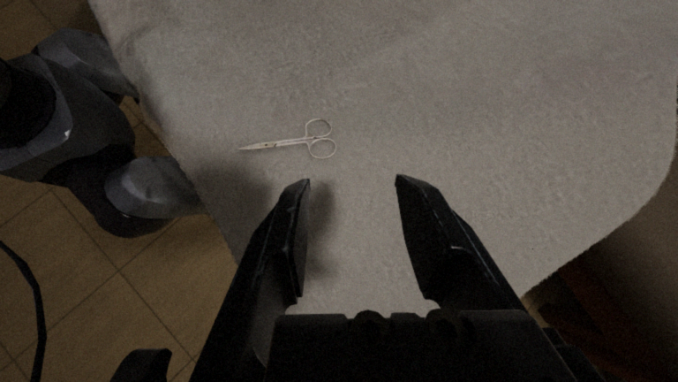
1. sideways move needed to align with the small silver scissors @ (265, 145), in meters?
left 0.067 meters
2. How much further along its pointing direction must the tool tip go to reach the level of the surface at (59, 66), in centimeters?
22.6 centimeters
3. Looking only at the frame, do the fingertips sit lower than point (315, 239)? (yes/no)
no
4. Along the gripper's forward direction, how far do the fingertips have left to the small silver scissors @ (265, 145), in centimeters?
8.5 centimeters
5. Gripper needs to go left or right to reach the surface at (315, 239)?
left
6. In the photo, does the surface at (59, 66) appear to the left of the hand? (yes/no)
yes
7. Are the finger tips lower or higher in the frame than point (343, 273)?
higher
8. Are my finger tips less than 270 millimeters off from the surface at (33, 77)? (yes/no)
no
